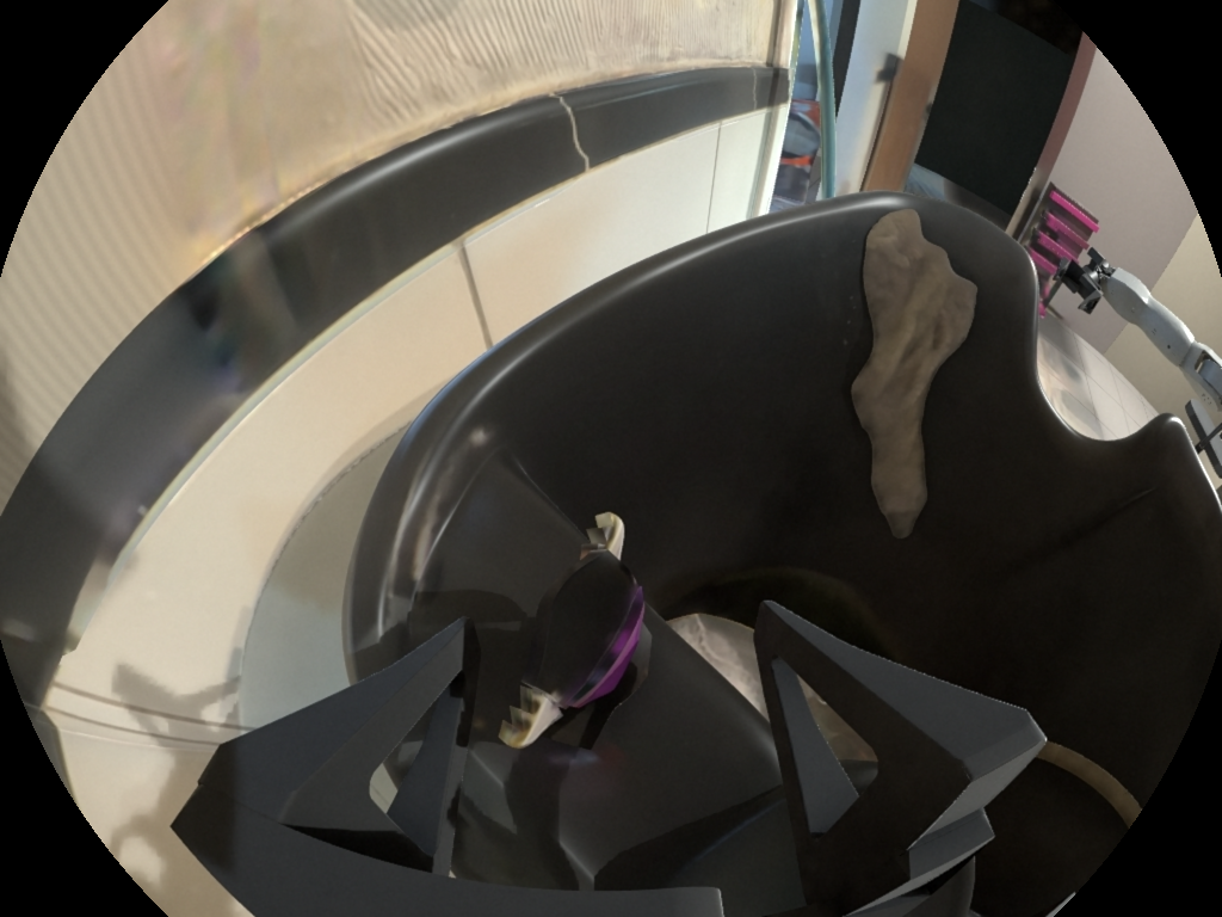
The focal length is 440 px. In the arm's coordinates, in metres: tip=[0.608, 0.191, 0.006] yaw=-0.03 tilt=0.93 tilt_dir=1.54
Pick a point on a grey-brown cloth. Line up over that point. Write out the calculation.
Grey-brown cloth: at (899, 282)
Where the gripper would land: (616, 643)
Gap right in the picture ≈ 0.229 m
Gap up in the picture ≈ 0.241 m
Picture right, in the arm's axes = (cos(yaw), sin(yaw)) = (cos(-0.03), sin(-0.03)) = (1.000, -0.030)
Picture up, in the arm's axes = (-sin(yaw), cos(yaw)) = (0.030, 1.000)
Move = gap right * picture right + gap up * picture up = 0.229 * (1.000, -0.030) + 0.241 * (0.030, 1.000) = (0.236, 0.234) m
Target = tip + move = (0.608, 0.191) + (0.236, 0.234) = (0.844, 0.425) m
Length of the move = sqrt(0.236^2 + 0.234^2) = 0.332 m
Lined up before the move (within 0.02 m)? 0.332 >= 0.02, so no
